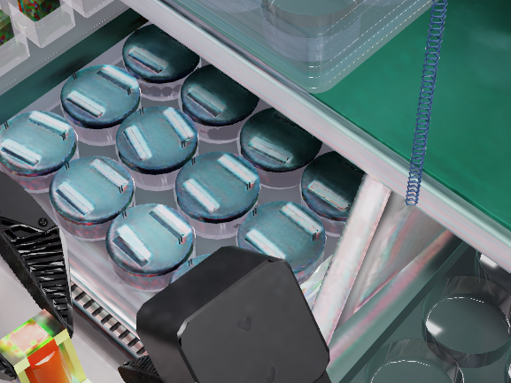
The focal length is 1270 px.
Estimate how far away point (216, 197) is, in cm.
91.1
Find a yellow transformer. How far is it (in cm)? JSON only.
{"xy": [35, 359], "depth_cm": 61.8}
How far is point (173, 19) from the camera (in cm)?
82.1
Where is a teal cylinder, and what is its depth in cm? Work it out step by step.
Position in the image: (142, 131)
Edge pixels: (116, 140), (197, 140)
Size in the image = 197 − 116 = 81 px
True size ≈ 6.1 cm
Depth = focal length × true size ÷ size in the image = 1270 × 6.1 ÷ 81 = 95.6 cm
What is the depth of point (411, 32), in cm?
78.9
